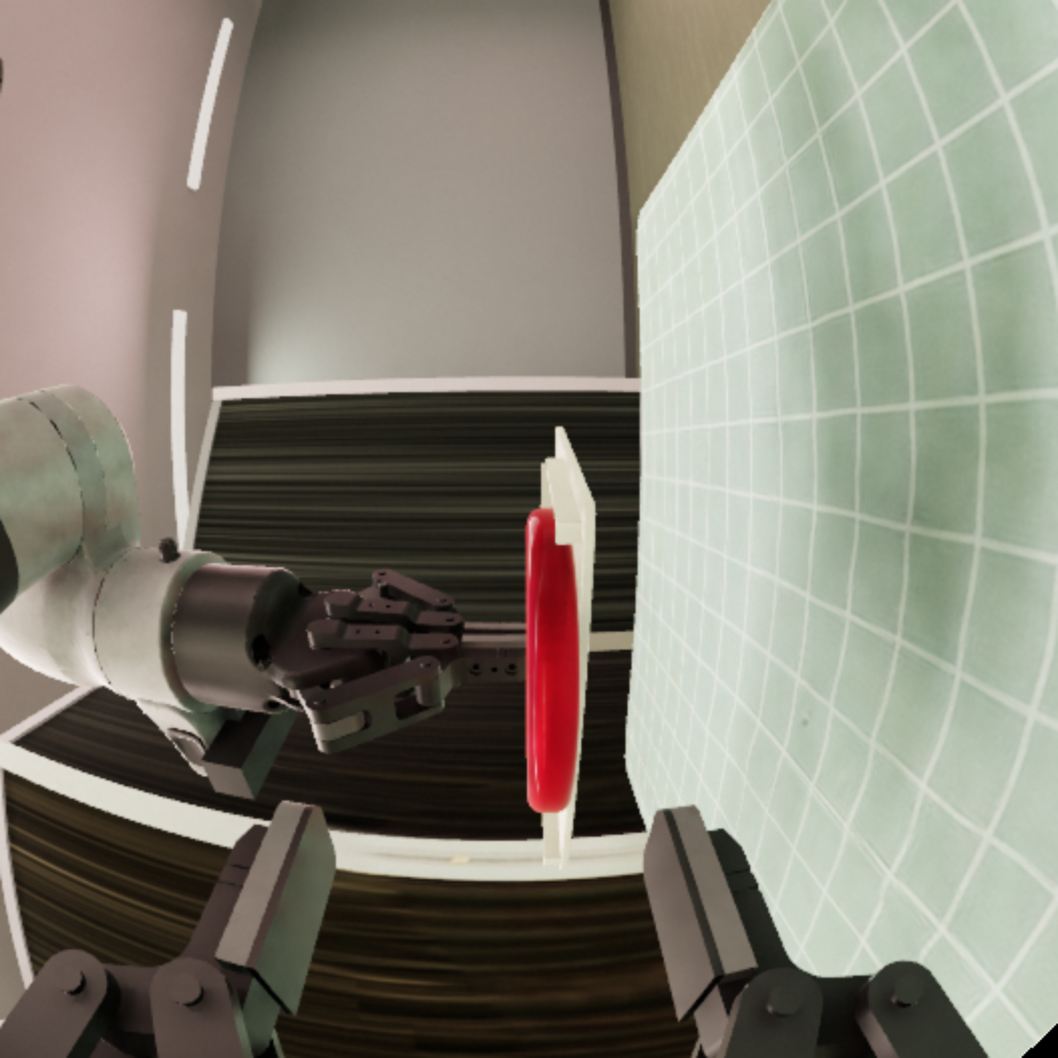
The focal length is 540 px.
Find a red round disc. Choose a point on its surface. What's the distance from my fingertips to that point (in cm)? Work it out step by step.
Where the fingertips would meet: at (487, 849), depth ≈ 8.4 cm
Red round disc: at (546, 719), depth ≈ 11.7 cm
Ahead = object depth - fingertip depth = 11.7 - 8.4 = 3.3 cm
Right of the fingertips ≈ 1.3 cm
Down from the fingertips ≈ -1.3 cm
Straight-line distance = √(ahead² + right² + down²) = √(3.3² + 1.3² + (-1.3)²) = 3.8 cm
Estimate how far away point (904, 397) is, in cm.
17.4
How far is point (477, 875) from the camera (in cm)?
52.7
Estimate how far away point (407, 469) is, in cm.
134.3
